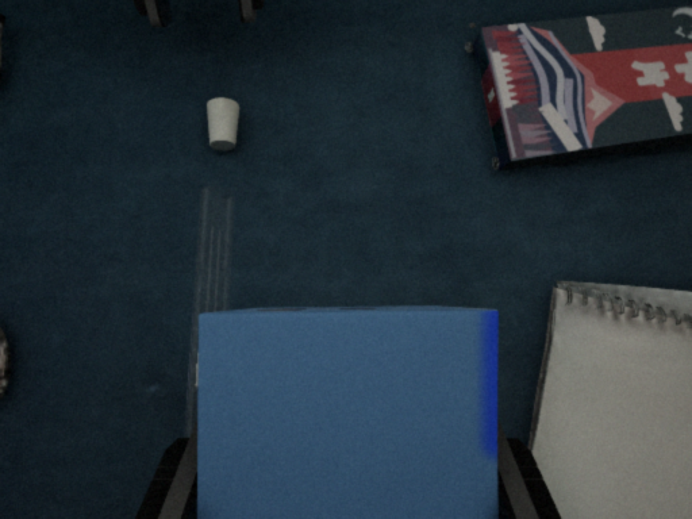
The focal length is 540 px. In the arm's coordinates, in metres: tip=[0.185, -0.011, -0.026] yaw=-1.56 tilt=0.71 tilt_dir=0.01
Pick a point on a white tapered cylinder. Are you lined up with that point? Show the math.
White tapered cylinder: at (223, 135)
Where the gripper would land if it went straight down: (346, 438)
Error right in the image ≈ -0.073 m
Error up in the image ≈ 0.171 m
Image right, in the arm's axes = (cos(yaw), sin(yaw)) = (cos(-1.56), sin(-1.56)) = (0.011, -1.000)
Image up, in the arm's axes = (-sin(yaw), cos(yaw)) = (1.000, 0.011)
Move = error right × image right + error up × image up = -0.073 × (0.011, -1.000) + 0.171 × (1.000, 0.011) = (0.170, 0.075) m
Target = tip + move = (0.185, -0.011) + (0.170, 0.075) = (0.355, 0.064) m
Length of the move = √(0.170² + 0.075²) = 0.186 m
Lined up (within 0.02 m)? 0.186 ≥ 0.02, so no
